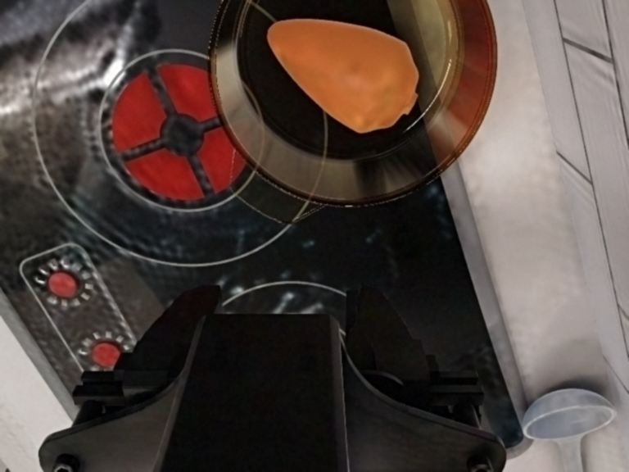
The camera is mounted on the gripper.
The camera is separated from the orange toy vegetable @ (316, 53) by 20.3 cm.
The width of the orange toy vegetable @ (316, 53) is 2.8 cm.
The range from the camera to the kitchen utensil @ (555, 424) is 29.8 cm.
Straight-line distance, the kitchen utensil @ (555, 424) to the orange toy vegetable @ (316, 53): 20.3 cm.
In real life, the orange toy vegetable @ (316, 53) is about 5.2 cm long.
